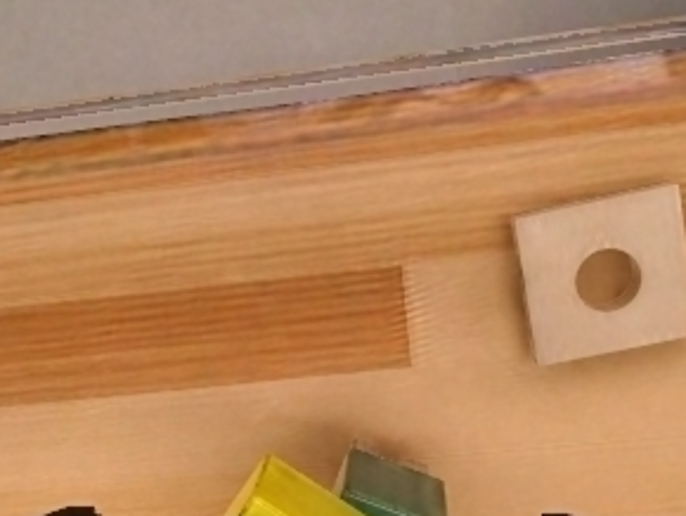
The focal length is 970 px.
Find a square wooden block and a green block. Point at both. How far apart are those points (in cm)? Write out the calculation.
Square wooden block: pixel (552, 263), depth ≈ 26.3 cm
Green block: pixel (424, 498), depth ≈ 25.0 cm
Difference across the image ≈ 7.2 cm
Depth difference = 26.3 - 25.0 = 1.3 cm
Distance = √(difference across the image² + depth difference²) = √(7.2² + 1.3²) = 7.3 cm
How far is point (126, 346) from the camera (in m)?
0.294
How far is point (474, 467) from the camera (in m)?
0.293
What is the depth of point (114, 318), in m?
0.291
